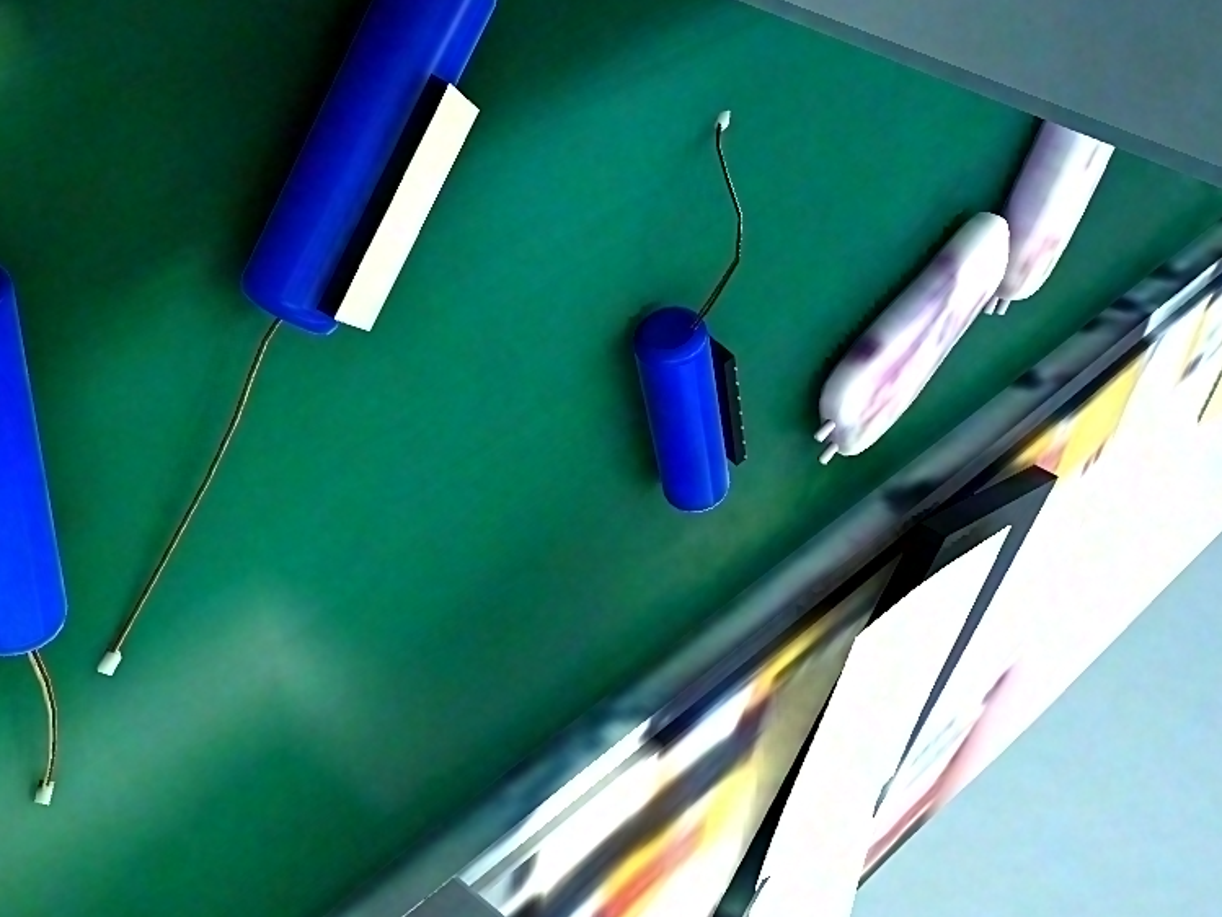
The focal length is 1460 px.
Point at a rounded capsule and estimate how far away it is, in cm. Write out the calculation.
Pixel: (894, 351)
Edges: (826, 442), (1006, 220)
Apparent size = sqrt((1006 - 826)^2 + (442 - 220)^2) = 286 px
True size: about 9.3 cm
Depth = focal length * true size / apparent size = 1460 * 9.3 / 286 = 47.5 cm
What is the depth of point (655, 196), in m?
0.35
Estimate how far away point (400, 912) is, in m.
0.42
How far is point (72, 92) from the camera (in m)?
0.23
